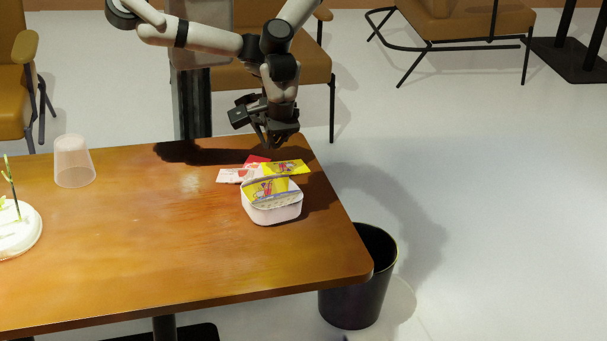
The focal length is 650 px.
Camera distance of the yellow printed paper at (x=297, y=164)?

1.65 m

Camera distance of the spot at (x=357, y=311)?

1.93 m

Camera distance of the clear cup at (x=66, y=166)?

1.50 m

Camera distance of the white dish at (x=274, y=217)?

1.43 m

Camera distance of the spot at (x=136, y=215)?

1.45 m

